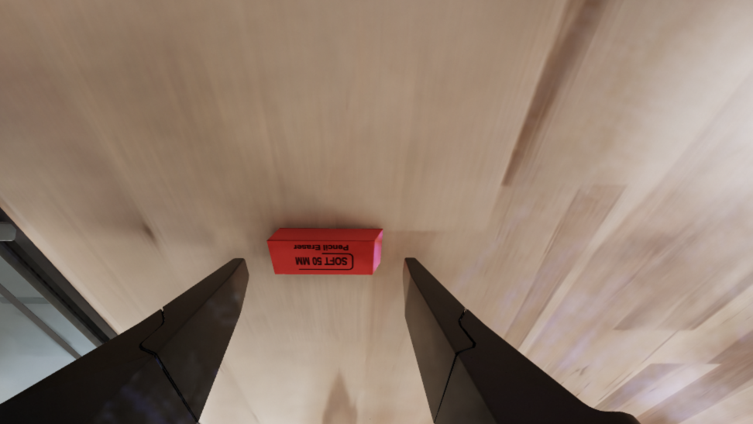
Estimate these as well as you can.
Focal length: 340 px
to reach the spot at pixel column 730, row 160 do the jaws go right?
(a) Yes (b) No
a
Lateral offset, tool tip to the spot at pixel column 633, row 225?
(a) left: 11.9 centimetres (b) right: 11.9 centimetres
b
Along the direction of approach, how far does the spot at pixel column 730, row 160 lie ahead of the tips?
0.6 centimetres.
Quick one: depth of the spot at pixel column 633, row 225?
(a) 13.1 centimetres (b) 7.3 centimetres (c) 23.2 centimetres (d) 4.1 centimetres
a
